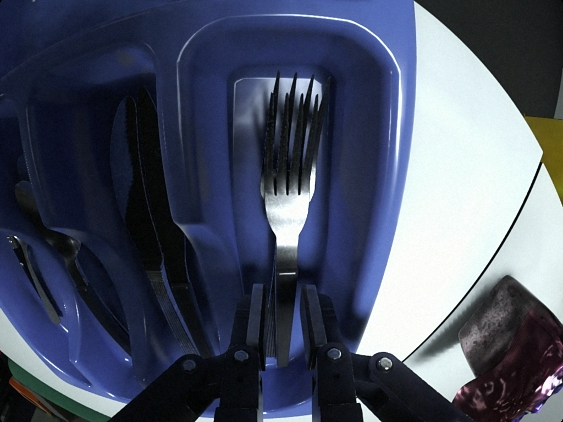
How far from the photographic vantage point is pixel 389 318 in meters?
0.173

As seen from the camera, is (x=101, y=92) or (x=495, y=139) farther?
(x=495, y=139)

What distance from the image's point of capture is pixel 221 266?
124 mm

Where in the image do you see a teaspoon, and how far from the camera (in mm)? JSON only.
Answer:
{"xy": [47, 301], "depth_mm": 128}

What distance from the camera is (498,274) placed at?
0.173 meters

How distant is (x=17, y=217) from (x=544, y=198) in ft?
1.421

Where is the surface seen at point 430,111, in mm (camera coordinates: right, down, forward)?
(81, -54, 107)

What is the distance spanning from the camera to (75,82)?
6.3 cm

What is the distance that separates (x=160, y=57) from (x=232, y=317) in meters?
0.140

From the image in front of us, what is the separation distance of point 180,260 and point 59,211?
0.229 ft

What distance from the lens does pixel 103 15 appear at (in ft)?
0.225

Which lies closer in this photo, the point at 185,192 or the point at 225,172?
the point at 185,192

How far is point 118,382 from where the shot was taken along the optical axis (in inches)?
5.86

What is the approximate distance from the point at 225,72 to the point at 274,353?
0.190 meters

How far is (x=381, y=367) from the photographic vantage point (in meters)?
0.066

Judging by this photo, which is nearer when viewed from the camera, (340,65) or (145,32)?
(145,32)

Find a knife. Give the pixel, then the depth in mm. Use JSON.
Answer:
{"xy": [132, 204], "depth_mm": 107}

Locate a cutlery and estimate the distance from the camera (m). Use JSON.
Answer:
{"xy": [287, 216], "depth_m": 0.113}

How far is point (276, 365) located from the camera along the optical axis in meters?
0.180

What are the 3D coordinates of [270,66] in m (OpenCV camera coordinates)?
(-0.005, -0.061, 0.089)
